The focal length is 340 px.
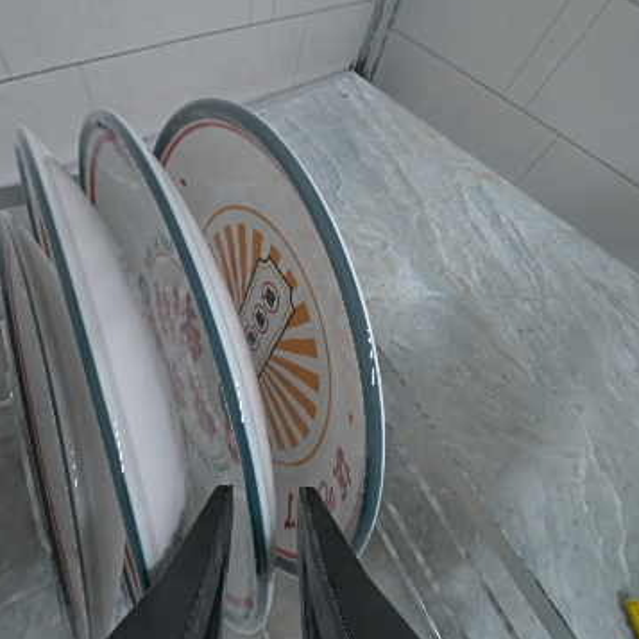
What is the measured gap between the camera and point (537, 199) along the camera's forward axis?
23.46 inches

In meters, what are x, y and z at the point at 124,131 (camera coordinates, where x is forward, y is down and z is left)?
(0.078, -0.044, 0.048)

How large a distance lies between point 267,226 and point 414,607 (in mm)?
259

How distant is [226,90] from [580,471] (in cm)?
55.8

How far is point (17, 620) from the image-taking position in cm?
15.4

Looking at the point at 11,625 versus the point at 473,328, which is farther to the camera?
the point at 473,328

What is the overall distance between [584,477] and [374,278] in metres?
0.248

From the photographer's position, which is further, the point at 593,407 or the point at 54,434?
the point at 593,407

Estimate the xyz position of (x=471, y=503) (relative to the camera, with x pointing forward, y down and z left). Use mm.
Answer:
(164, 86, -65)

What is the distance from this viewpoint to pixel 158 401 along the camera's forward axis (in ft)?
0.235

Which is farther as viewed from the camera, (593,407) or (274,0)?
(274,0)

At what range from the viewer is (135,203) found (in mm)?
138

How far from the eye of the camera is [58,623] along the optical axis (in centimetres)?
16.0

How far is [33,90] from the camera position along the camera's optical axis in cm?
28.3

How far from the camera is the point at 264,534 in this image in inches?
2.66

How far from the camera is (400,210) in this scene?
0.439 metres

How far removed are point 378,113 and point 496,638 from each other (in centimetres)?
59.3
